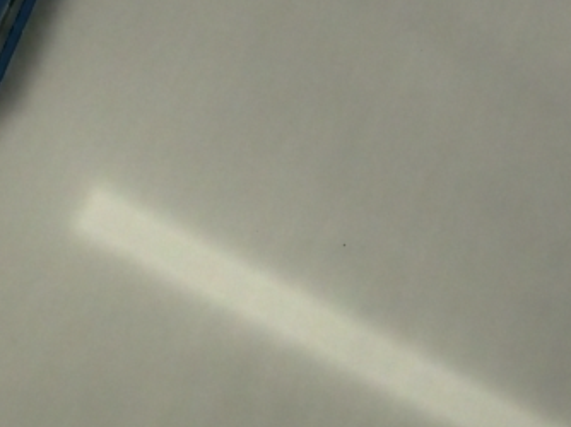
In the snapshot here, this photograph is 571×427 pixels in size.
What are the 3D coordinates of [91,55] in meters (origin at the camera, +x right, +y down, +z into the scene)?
(-0.025, -0.020, 0.147)

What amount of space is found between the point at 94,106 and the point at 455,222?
0.050 metres

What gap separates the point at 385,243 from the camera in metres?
0.150

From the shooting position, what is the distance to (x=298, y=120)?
0.499 ft

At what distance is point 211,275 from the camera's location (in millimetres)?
143

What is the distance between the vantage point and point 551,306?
0.506 feet

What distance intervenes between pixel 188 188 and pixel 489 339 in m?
0.044

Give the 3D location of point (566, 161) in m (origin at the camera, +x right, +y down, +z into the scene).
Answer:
(0.040, -0.007, 0.162)

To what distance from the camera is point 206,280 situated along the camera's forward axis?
0.142 metres

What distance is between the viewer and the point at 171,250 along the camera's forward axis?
0.142 metres

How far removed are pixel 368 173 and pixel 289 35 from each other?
0.022m

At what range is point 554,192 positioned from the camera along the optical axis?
160 millimetres

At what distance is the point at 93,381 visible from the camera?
0.135 m

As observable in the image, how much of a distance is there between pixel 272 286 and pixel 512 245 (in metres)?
0.034

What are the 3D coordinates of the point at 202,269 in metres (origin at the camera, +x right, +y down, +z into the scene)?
(-0.010, 0.007, 0.142)

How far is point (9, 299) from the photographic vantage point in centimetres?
13.5
